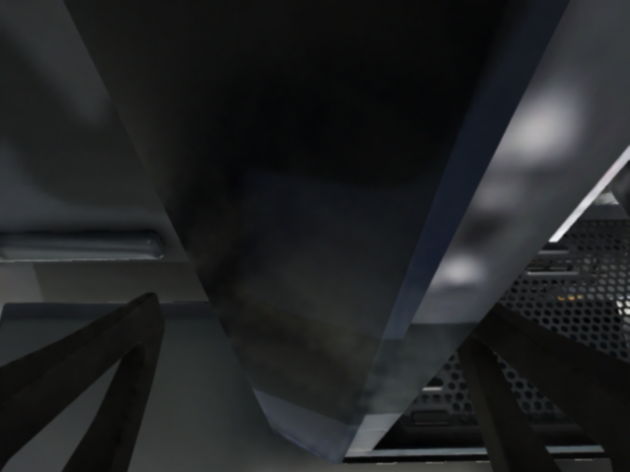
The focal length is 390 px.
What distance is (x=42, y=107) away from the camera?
0.840 feet

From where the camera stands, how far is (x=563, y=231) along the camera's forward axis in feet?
0.82

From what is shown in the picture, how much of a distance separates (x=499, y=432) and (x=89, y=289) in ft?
1.57

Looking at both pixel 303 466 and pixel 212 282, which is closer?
pixel 212 282

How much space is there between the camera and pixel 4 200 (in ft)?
1.08

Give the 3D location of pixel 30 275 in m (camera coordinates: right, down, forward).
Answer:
(-0.317, 0.044, 0.429)

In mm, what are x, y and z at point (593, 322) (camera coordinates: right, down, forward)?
(197, 62, 274)

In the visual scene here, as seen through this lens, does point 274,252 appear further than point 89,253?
No

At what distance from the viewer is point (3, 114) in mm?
260

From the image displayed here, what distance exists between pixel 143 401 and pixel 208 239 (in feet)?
0.22

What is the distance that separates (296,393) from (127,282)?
0.39 m

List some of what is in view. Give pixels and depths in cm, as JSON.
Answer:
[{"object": "long dark bar", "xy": [127, 241], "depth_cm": 35.5}]

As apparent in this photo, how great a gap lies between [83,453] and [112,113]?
23.2 centimetres

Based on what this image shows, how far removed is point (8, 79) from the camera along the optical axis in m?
0.24

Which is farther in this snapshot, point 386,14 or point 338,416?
point 338,416

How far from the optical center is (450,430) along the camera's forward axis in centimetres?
23.4

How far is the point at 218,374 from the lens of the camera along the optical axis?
0.32 m

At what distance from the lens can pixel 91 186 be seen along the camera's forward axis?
317 mm
